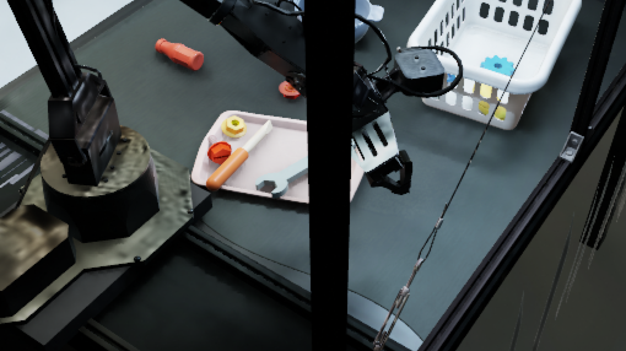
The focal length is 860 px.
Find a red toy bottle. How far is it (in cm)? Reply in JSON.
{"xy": [178, 52], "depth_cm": 129.6}
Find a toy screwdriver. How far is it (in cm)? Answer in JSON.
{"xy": [239, 154], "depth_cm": 115.2}
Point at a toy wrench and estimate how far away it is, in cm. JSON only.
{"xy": [281, 177], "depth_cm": 113.6}
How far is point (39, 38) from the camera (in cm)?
86.1
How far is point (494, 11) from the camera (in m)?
1.40
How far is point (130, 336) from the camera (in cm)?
97.6
